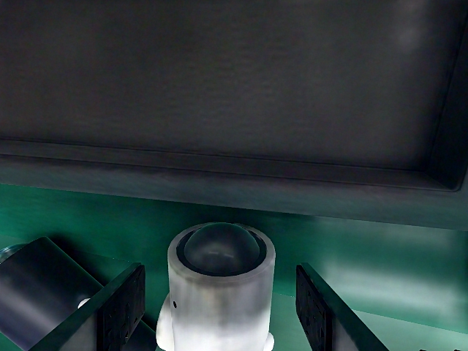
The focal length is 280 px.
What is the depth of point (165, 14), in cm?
12.3
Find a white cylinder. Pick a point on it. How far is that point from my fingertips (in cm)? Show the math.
Where the fingertips would meet: at (220, 288), depth: about 13.7 cm
White cylinder: at (221, 303), depth: about 11.6 cm
Forward = object depth - fingertip depth = 11.6 - 13.7 = -2.1 cm
Right of the fingertips: about 0.1 cm
Down from the fingertips: about -0.2 cm
Distance = sqrt(forward^2 + right^2 + down^2) = sqrt((-2.1)^2 + 0.1^2 + (-0.2)^2) = 2.1 cm
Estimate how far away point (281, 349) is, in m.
0.19
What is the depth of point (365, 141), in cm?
12.6
